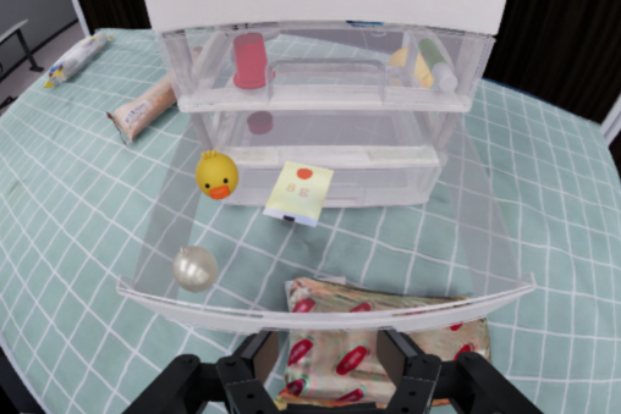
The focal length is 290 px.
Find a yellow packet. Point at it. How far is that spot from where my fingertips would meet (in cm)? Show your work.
Where the fingertips would meet: at (327, 340), depth ≈ 14.4 cm
Yellow packet: at (285, 202), depth ≈ 19.4 cm
Ahead = object depth - fingertip depth = 19.4 - 14.4 = 5.0 cm
Right of the fingertips ≈ -2.8 cm
Down from the fingertips ≈ -7.4 cm
Straight-line distance = √(ahead² + right² + down²) = √(5.0² + (-2.8)² + (-7.4)²) = 9.4 cm
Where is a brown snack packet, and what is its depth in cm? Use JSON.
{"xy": [158, 101], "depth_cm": 35.8}
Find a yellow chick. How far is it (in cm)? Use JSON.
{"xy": [218, 170], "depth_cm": 18.6}
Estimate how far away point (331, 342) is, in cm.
16.0
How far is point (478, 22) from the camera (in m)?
0.137
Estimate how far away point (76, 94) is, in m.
0.450
